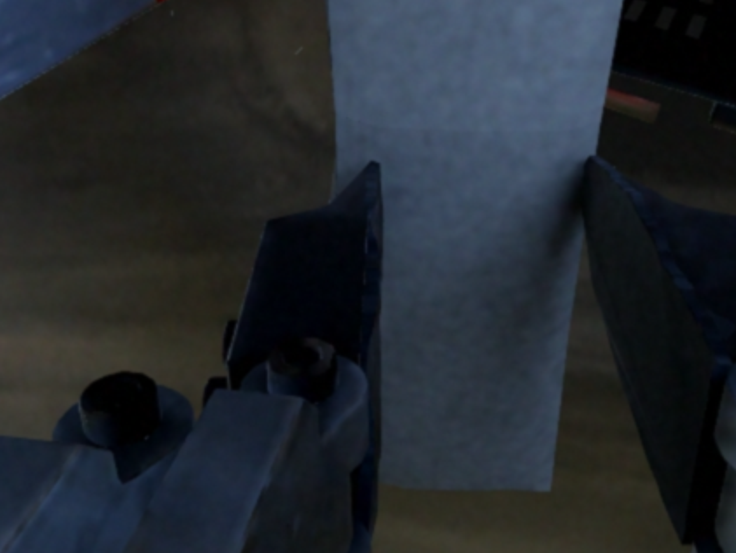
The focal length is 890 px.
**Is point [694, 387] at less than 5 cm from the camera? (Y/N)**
N.

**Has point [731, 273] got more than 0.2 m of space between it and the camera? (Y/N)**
N.

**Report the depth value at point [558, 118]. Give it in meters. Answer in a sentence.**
Along the camera's viewing axis, point [558, 118] is 0.117 m out.

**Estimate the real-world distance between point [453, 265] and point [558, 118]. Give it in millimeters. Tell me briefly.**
Straight-line distance, point [453, 265] to point [558, 118]: 27 mm.

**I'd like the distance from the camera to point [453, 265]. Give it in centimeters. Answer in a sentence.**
In camera coordinates, point [453, 265] has a depth of 13.1 cm.

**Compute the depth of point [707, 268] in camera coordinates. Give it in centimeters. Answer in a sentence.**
Seen from the camera, point [707, 268] lies at a depth of 8.4 cm.

